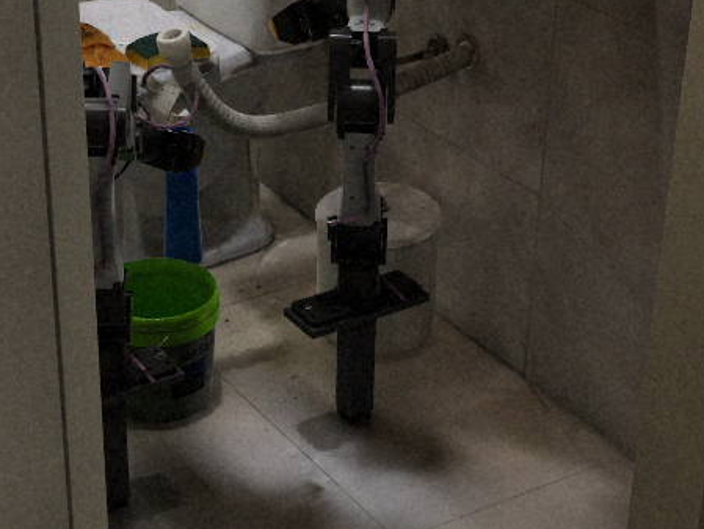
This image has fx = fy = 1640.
So which is further, the point at 68,197 or the point at 317,2?
the point at 317,2
Find the depth of the white corrugated drain hose at 290,121. Roughly is fine.
roughly 2.5 metres
Estimate the distance between the camera and the point at 154,105. Roughly is fine.
roughly 2.5 metres
Between the point at 24,197 and the point at 358,234, which is nearer the lens?
the point at 24,197
